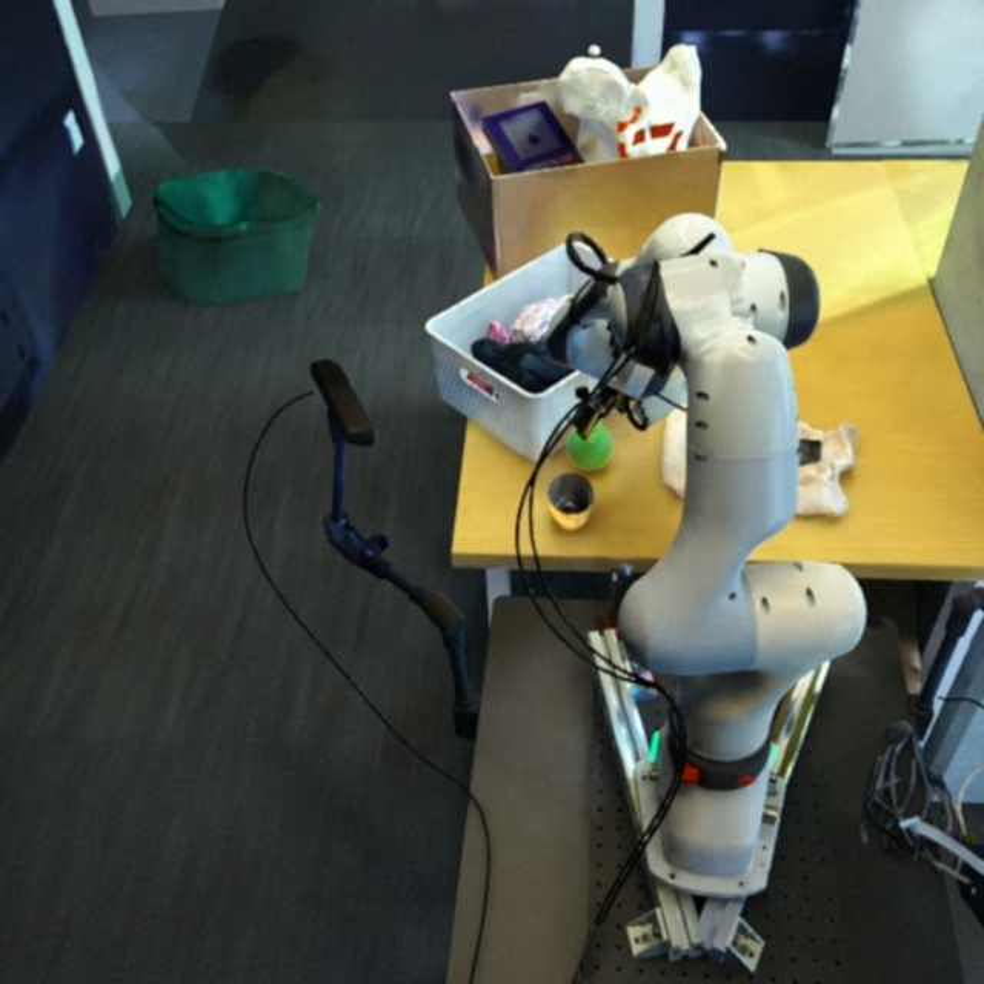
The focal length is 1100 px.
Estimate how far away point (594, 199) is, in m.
2.161
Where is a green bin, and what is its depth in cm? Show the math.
Location: (245, 231)
Edge pixels: (232, 169), (245, 300)
Apparent size = √((245 - 232)² + (300 - 169)²) = 132 px
Actual size ≈ 43.9 cm
Distance = focal length × actual size / apparent size = 1100 × 43.9 / 132 = 365.8 cm
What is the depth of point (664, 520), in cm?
180.9
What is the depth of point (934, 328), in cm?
214.2
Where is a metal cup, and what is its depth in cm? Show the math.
Location: (572, 497)
Edge pixels: (549, 501), (593, 501)
Apparent size = 593 - 549 = 44 px
Actual size ≈ 7.3 cm
Distance = focal length × actual size / apparent size = 1100 × 7.3 / 44 = 182.5 cm
